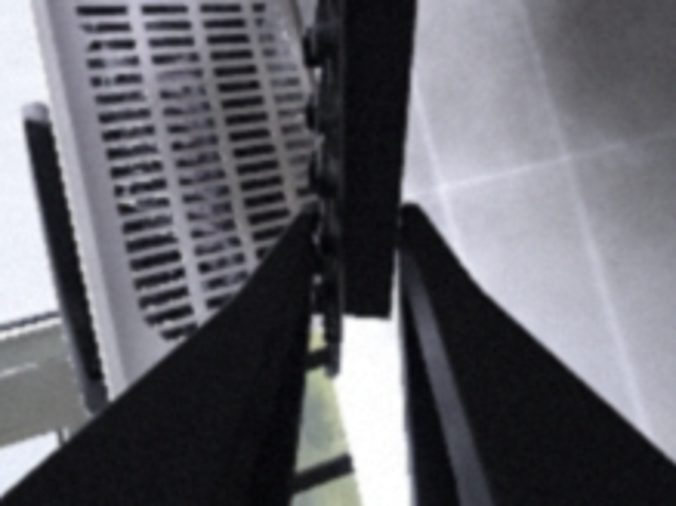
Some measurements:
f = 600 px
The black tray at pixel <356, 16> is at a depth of 3 inches.
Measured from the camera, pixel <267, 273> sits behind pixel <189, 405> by 1 inch.
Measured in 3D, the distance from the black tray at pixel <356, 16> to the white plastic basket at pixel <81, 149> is 9 inches.
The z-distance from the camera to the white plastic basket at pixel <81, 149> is 11 inches.
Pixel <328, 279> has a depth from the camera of 4 inches.
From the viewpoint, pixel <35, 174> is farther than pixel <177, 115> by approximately 3 inches.
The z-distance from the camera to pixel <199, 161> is 12 inches.
